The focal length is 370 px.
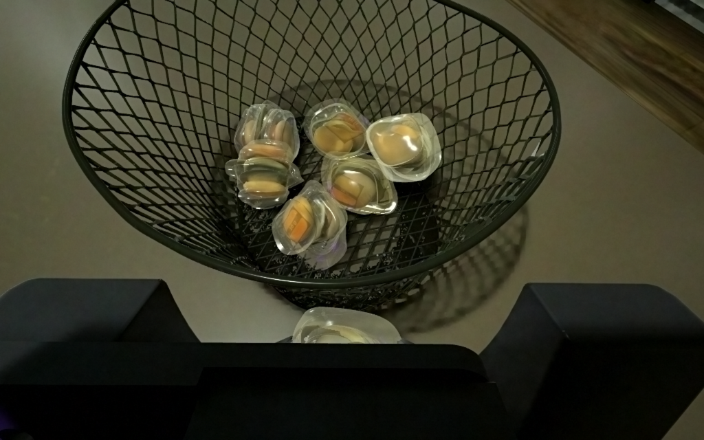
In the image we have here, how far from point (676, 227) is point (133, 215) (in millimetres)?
302

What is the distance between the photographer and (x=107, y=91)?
0.539 feet

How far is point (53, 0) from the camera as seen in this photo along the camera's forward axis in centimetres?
34.8

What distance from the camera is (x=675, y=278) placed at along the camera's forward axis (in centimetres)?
22.1

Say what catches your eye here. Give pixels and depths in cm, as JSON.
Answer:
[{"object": "black wire mesh basket", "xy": [291, 285], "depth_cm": 10.5}, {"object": "small clear plastic package", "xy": [326, 218], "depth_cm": 20.1}]

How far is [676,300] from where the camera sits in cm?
4.7

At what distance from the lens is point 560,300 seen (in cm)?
4.7

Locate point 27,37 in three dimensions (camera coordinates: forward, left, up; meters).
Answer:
(0.322, 0.281, 0.158)

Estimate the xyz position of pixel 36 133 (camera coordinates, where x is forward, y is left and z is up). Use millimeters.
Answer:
(271, 231, 63)

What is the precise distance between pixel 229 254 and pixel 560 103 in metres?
0.271

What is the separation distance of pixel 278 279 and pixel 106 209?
0.640 ft

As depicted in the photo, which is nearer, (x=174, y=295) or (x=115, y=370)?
(x=115, y=370)

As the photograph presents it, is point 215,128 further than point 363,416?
Yes

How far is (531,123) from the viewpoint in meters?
0.280

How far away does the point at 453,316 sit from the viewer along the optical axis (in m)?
0.210

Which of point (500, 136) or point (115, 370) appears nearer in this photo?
point (115, 370)

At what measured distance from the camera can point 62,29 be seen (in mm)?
328

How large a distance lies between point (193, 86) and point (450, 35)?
22.3 centimetres
